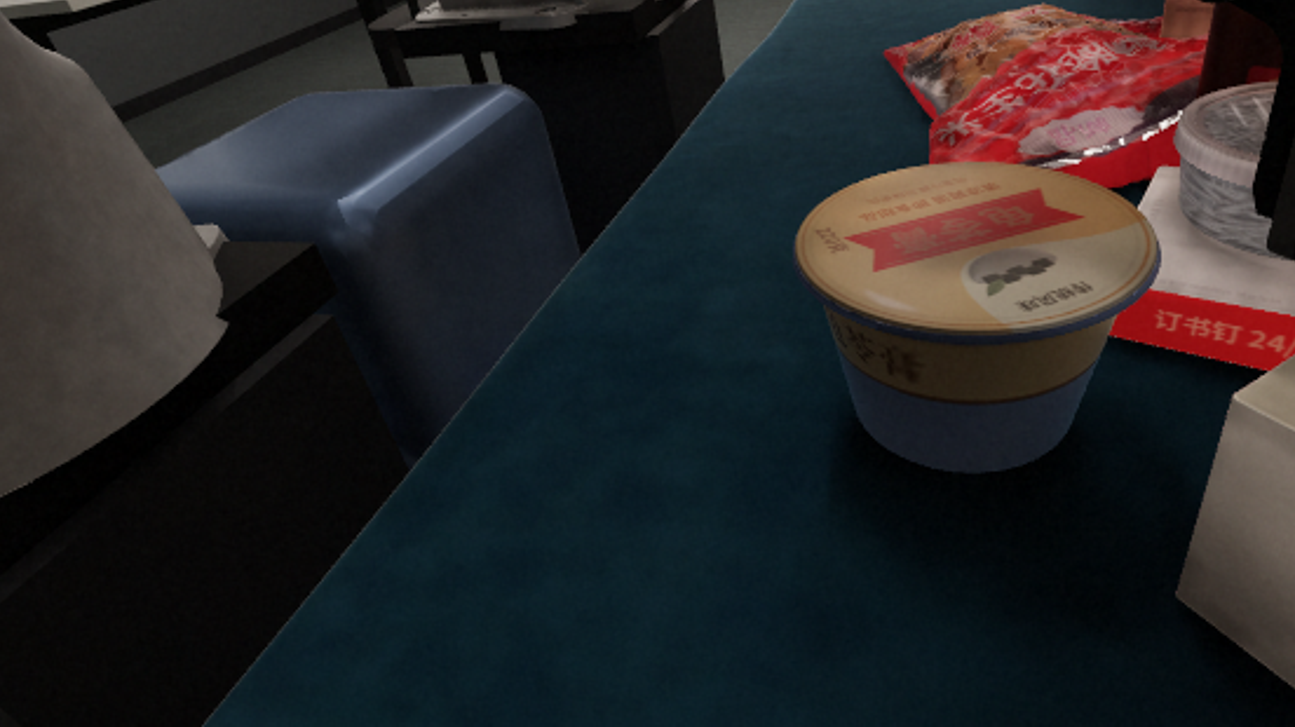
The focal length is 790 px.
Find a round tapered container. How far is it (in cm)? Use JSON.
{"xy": [998, 345], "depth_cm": 15.2}
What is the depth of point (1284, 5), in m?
0.13
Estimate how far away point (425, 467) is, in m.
0.21
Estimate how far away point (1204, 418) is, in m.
0.19
